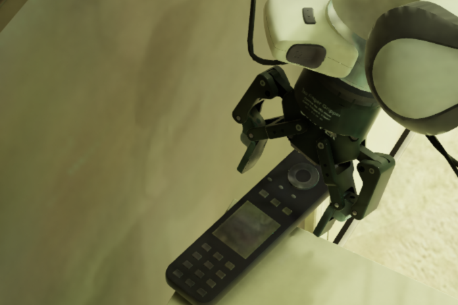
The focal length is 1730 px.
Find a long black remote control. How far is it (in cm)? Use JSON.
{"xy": [254, 225], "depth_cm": 154.1}
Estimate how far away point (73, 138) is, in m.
1.394
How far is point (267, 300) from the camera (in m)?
1.520
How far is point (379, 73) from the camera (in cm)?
128.6
